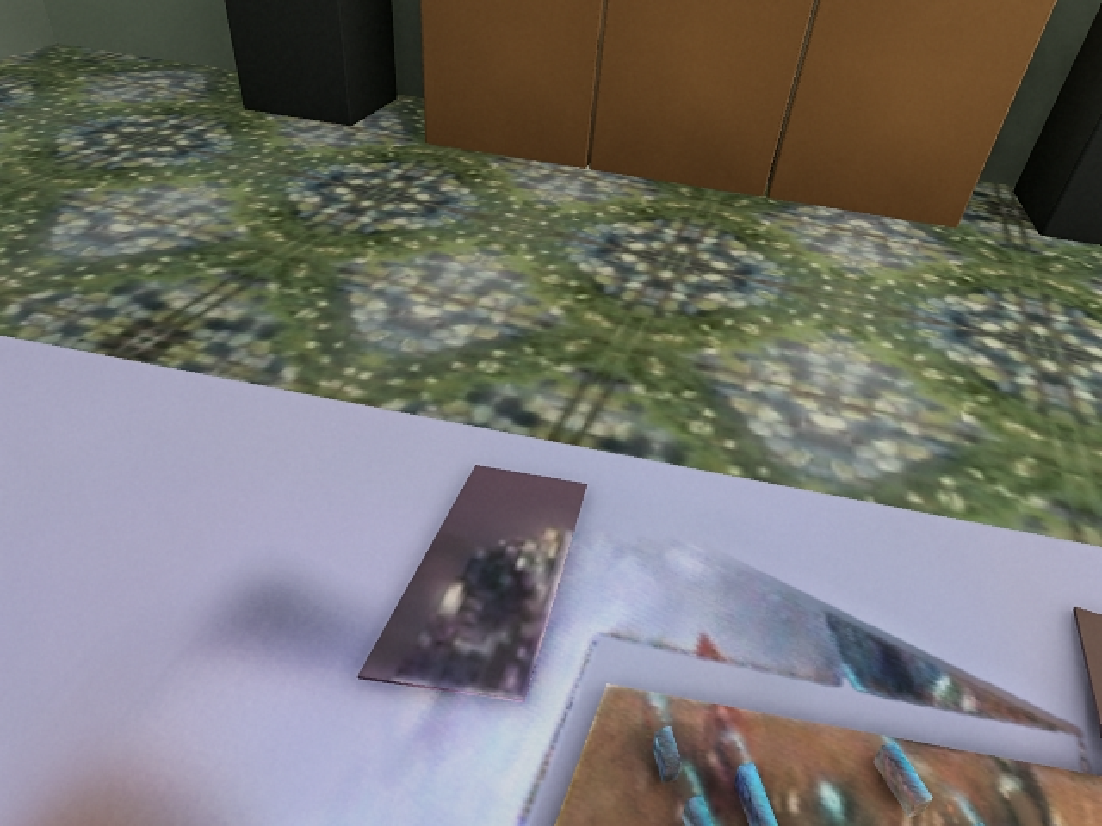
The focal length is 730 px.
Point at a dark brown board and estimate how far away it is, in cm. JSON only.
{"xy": [441, 635], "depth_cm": 26.2}
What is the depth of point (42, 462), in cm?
32.0
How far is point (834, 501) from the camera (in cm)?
33.6
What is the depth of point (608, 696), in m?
0.25
